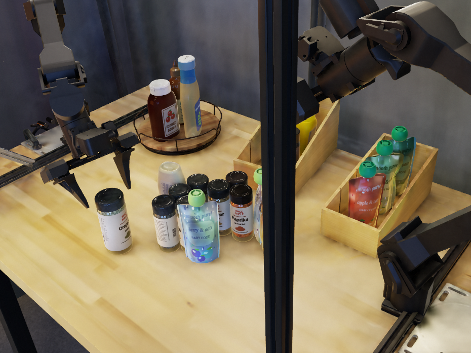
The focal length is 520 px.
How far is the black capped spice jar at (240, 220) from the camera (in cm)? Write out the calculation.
Real span ≈ 4.4 cm
Edge pixels: (230, 221), (253, 220)
Span in the image = √((253 - 230)² + (221 - 220)²) = 23 px
Depth = focal length × real span / span in the image = 520 × 4.4 / 23 = 99.5 cm
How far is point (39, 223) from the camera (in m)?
1.137
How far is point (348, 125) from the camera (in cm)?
152.1
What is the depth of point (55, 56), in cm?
96.7
